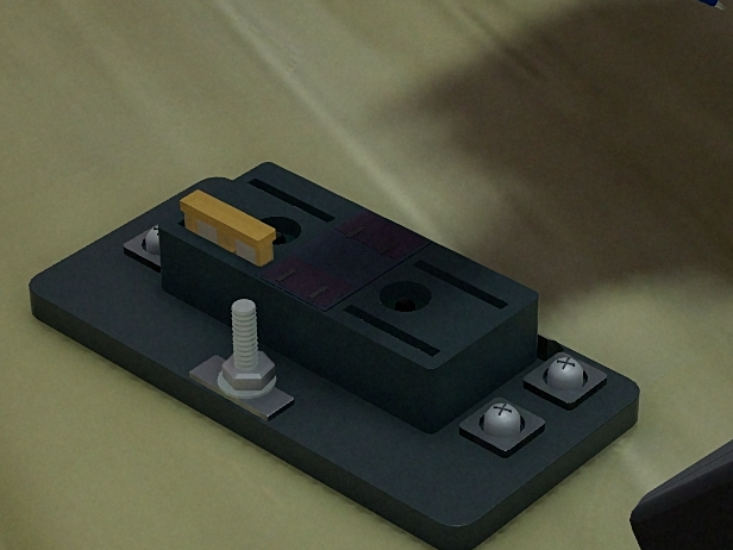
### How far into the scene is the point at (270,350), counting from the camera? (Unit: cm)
About 42 centimetres

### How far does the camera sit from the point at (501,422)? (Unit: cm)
About 40 centimetres

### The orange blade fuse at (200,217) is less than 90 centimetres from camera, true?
Yes

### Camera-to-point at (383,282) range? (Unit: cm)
About 42 centimetres

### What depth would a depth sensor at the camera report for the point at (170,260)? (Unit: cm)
About 43 centimetres

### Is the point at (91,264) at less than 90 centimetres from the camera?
Yes

